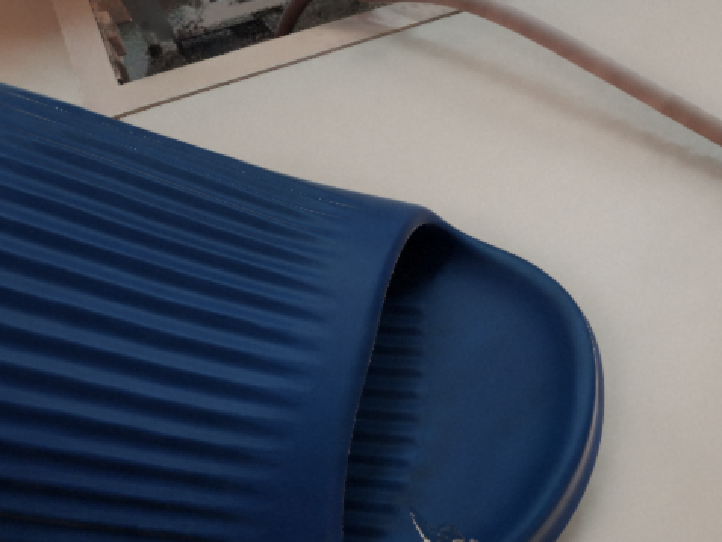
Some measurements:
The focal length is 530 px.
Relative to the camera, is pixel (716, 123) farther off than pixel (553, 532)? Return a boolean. true
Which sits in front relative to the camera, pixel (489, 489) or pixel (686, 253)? Pixel (489, 489) sits closer.
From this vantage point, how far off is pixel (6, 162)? Somewhere near 0.105 m.
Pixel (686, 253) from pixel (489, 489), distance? Roughly 0.110 m.
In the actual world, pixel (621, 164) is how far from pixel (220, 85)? Straight line: 0.152 m.
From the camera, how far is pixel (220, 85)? Somewhere near 0.228 m.
